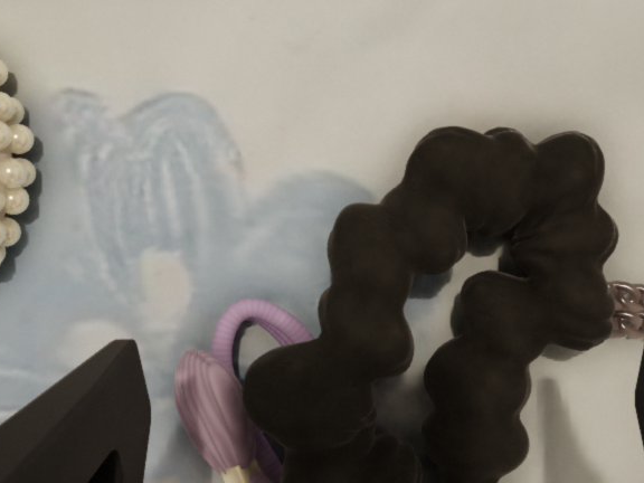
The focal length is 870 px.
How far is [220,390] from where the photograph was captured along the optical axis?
16.2cm

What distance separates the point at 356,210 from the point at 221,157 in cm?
3.8

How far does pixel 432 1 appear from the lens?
6.65 inches

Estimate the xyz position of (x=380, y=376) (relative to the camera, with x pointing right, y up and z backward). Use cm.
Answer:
(1.0, -2.4, -15.4)

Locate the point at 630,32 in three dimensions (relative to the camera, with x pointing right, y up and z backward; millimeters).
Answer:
(61, 41, -169)

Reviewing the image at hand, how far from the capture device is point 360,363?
151mm

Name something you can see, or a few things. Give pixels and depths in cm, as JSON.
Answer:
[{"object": "black scrunchie", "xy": [466, 396], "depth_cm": 15.8}, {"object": "white pearl hair tie", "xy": [0, 116], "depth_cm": 17.0}]

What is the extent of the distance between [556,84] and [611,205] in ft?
0.09

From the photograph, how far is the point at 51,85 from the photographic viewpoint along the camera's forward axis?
7.07 inches

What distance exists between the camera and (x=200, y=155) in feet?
0.58

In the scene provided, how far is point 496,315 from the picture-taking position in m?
0.16

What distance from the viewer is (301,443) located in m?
0.15

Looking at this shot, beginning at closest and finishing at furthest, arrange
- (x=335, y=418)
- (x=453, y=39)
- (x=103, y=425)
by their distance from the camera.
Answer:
(x=103, y=425) → (x=335, y=418) → (x=453, y=39)

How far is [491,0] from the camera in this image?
0.551ft

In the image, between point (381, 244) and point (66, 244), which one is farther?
point (66, 244)

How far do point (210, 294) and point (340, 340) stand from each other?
0.133 feet

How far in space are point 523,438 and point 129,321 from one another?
0.08 metres

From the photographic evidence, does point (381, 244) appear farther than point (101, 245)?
No
